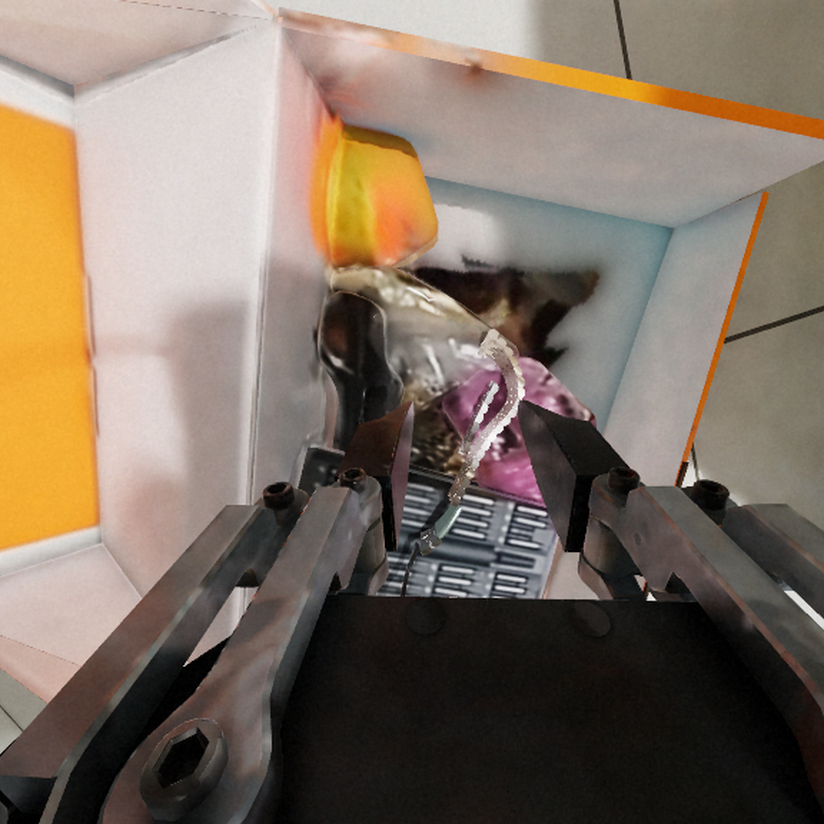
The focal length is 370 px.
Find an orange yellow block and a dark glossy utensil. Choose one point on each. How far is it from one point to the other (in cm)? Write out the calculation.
Orange yellow block: at (372, 163), depth ≈ 15.5 cm
Dark glossy utensil: at (352, 322), depth ≈ 17.4 cm
Gap across the image ≈ 6.4 cm
Depth gap = 17.4 - 15.5 = 1.9 cm
Total distance = √(gap across the image² + depth gap²) = √(6.4² + 1.9²) = 6.7 cm
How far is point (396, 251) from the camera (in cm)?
16.9
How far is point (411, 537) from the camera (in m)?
0.197
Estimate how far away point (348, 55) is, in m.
0.106
